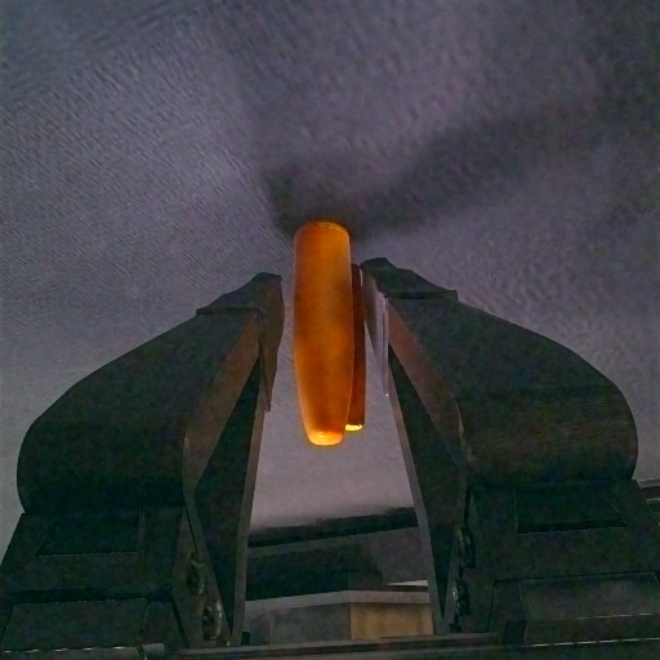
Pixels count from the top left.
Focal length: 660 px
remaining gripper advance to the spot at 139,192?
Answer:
0.006 metres
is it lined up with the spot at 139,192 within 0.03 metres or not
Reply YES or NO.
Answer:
NO
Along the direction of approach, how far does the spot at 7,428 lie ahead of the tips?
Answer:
0.050 metres
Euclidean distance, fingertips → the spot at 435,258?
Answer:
0.032 metres
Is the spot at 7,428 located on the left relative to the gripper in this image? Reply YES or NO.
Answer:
YES
